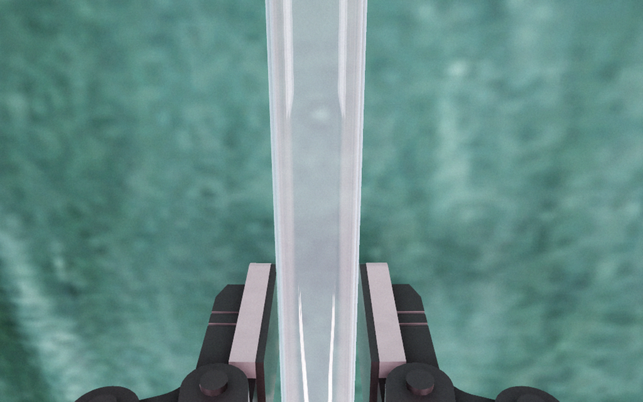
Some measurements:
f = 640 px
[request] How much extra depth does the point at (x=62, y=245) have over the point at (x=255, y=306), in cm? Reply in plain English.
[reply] From the camera, the point at (x=62, y=245) is more distant than the point at (x=255, y=306) by 4.3cm.
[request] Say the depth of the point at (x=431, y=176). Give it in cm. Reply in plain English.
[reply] The point at (x=431, y=176) has a depth from the camera of 16.8cm.
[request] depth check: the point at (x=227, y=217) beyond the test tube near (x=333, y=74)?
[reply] Yes
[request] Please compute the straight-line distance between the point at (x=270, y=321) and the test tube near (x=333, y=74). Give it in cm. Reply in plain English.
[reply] Between the point at (x=270, y=321) and the test tube near (x=333, y=74), the distance is 5.3cm.
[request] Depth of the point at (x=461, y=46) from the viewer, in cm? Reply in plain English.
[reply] From where the picture was taken, the point at (x=461, y=46) is about 15.2cm away.
